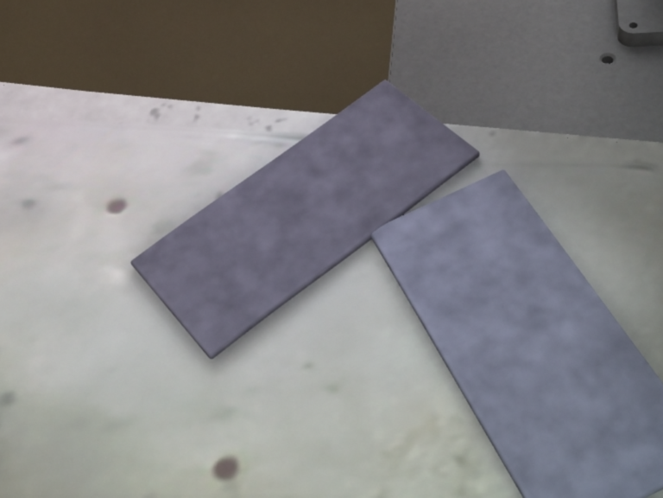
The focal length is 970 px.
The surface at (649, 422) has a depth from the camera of 250 millimetres.
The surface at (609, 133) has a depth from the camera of 745 millimetres.
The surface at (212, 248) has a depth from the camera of 303 millimetres.
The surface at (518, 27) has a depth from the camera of 825 millimetres.
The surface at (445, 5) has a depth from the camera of 854 millimetres.
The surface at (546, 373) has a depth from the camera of 262 millimetres.
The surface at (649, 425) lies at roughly 249 millimetres from the camera.
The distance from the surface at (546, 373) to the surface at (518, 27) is 613 millimetres.
